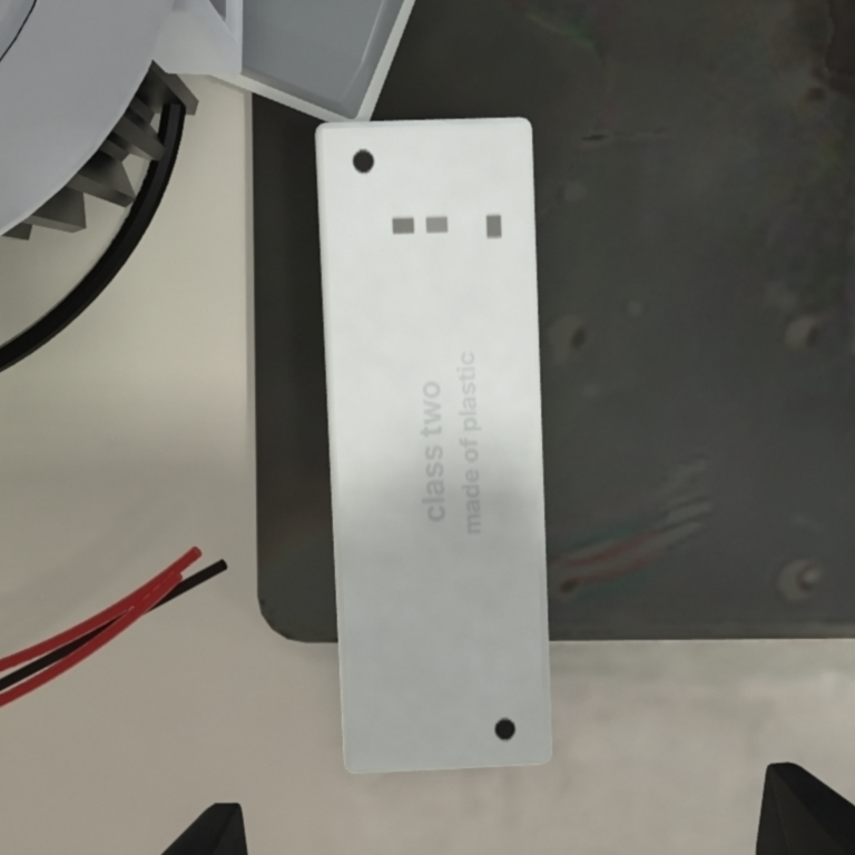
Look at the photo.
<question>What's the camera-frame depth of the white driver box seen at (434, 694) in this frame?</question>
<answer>0.144 m</answer>
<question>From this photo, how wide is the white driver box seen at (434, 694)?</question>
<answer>0.030 m</answer>
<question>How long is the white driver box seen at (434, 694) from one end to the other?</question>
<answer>0.091 m</answer>
